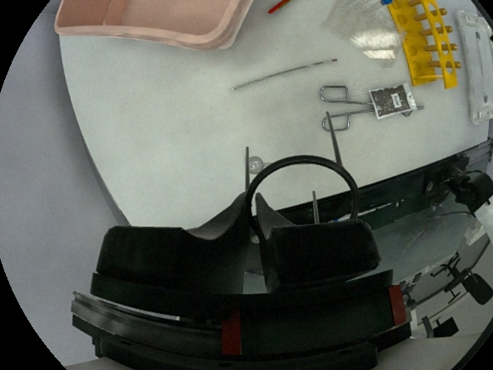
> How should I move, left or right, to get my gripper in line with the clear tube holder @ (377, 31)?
right
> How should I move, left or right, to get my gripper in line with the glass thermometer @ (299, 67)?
right
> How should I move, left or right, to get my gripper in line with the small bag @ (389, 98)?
right
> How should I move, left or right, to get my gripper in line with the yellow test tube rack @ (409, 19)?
right
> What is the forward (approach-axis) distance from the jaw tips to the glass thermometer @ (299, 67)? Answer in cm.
about 20.7 centimeters
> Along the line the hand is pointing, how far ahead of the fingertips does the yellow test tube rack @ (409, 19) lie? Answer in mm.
about 253 millimeters
